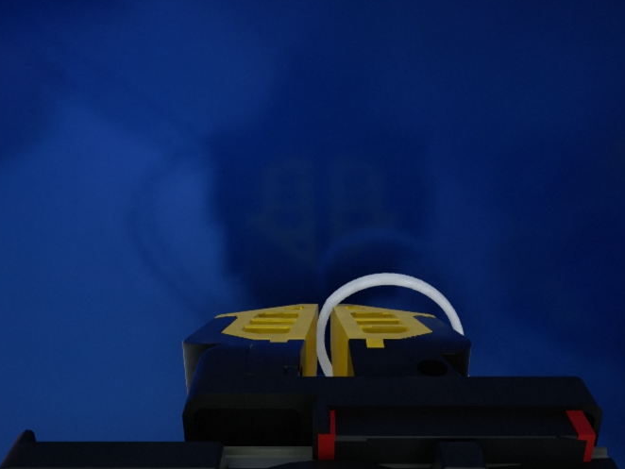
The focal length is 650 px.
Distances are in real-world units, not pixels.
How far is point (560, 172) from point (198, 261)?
0.113m

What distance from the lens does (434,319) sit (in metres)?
0.163

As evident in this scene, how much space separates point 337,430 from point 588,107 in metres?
0.131

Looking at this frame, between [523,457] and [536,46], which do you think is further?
[536,46]

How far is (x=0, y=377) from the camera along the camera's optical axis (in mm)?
221

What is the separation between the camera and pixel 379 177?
195 mm

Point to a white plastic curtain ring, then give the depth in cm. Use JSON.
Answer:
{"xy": [417, 285], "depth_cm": 18.5}

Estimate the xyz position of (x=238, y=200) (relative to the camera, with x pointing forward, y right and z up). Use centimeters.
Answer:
(19.7, -2.2, 1.0)

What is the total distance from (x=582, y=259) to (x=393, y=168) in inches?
2.69

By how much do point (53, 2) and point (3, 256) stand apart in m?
0.079

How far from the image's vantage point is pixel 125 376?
22.1cm

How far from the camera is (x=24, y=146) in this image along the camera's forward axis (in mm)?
191

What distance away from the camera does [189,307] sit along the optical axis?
0.211m

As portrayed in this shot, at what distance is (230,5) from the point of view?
17.6cm

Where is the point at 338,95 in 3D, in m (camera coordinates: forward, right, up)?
(0.185, 0.007, 0.039)

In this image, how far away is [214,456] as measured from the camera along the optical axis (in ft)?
0.323

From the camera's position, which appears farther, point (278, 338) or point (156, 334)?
point (156, 334)
